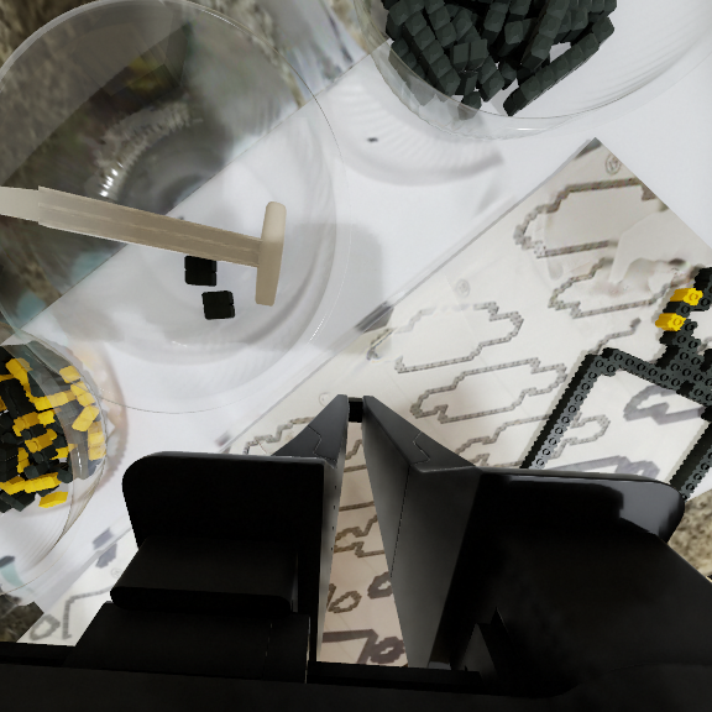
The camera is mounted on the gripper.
TCP lateral offset to the black block located at column 477, row 78 ... Right by 6.2 centimetres.
the black block located at column 477, row 78 observed depth ... 13.7 centimetres.
the black block located at column 477, row 78 vertical alignment error from the tool axis, hand camera ... Up by 14.1 centimetres.
